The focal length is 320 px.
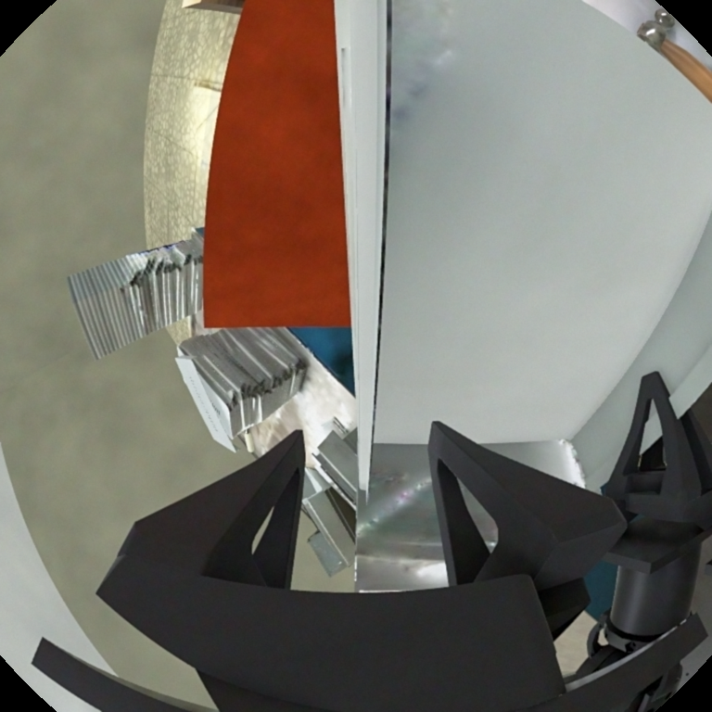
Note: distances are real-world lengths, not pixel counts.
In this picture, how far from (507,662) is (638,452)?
19.2cm

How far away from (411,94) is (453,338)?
0.101 meters

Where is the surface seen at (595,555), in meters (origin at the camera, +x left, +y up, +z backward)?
(-0.048, -0.040, -0.042)

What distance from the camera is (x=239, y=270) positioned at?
0.224 m

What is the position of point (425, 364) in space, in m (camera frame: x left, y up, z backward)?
(-0.034, -0.004, -0.155)

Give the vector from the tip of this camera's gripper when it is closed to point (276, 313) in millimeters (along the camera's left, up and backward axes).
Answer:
(73, 68, -154)

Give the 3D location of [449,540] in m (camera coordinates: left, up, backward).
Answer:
(-0.029, -0.058, -0.087)

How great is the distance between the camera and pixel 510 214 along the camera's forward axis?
90mm

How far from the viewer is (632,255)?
10.1 centimetres

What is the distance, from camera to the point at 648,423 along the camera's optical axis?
0.435 ft

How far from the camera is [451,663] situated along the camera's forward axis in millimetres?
26

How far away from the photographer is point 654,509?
0.332 ft

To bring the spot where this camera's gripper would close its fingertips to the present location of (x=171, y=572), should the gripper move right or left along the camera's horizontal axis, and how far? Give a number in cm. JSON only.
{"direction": "left", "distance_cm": 3.3}

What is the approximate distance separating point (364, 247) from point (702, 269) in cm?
18.1

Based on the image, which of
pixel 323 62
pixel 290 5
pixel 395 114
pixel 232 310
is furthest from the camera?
pixel 232 310

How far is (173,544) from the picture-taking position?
40 mm

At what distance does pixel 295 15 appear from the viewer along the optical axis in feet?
0.316

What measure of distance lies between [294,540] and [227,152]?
19.9cm

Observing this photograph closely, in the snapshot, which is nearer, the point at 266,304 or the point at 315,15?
the point at 315,15

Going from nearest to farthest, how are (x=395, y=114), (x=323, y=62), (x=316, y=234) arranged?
(x=395, y=114), (x=323, y=62), (x=316, y=234)

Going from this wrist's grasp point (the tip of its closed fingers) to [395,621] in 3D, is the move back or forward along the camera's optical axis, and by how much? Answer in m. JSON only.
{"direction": "back", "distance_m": 0.085}

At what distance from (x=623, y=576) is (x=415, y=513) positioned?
14.5cm

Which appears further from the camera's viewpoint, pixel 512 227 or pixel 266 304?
pixel 266 304

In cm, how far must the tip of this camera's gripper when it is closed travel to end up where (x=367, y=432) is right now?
2.8

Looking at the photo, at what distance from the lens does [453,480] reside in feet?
0.329

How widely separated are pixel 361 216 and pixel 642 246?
131 mm

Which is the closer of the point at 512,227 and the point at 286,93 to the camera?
the point at 512,227
